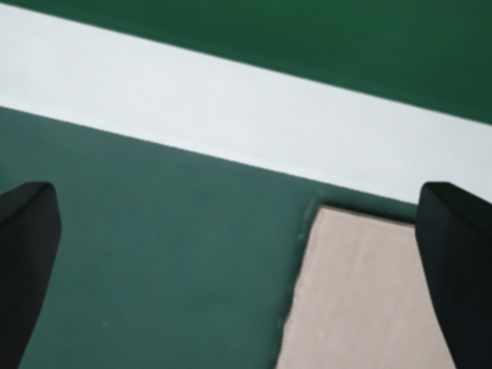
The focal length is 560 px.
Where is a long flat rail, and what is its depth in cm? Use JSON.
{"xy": [211, 90], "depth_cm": 22.2}
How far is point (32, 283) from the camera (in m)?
0.08
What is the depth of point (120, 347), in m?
0.27
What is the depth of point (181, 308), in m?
0.26
